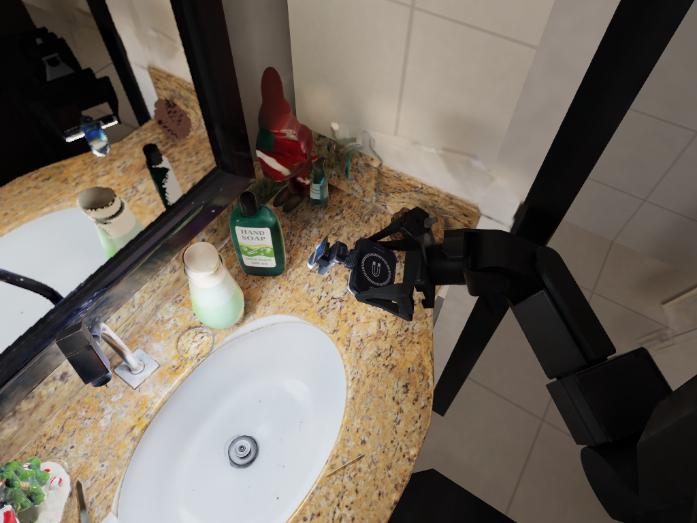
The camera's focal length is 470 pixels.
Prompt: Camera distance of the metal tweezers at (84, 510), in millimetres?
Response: 589 mm

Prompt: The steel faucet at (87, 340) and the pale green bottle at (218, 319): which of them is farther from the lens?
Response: the pale green bottle

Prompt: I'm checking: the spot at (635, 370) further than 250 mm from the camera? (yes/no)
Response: yes

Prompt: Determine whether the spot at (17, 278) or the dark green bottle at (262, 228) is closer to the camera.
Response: the spot at (17, 278)

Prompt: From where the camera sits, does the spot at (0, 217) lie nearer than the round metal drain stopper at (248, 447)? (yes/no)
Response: yes

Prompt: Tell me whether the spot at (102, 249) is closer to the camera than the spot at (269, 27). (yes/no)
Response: yes

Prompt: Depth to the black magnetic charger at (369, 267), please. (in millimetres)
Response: 659 mm

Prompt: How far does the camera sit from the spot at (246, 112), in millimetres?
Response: 748 mm

